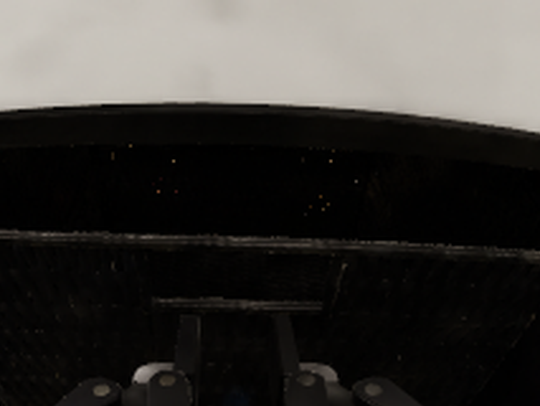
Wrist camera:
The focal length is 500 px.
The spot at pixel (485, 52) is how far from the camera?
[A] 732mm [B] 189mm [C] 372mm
B
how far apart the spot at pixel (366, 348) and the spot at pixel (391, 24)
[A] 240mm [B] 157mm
B
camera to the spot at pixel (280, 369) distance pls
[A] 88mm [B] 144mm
B
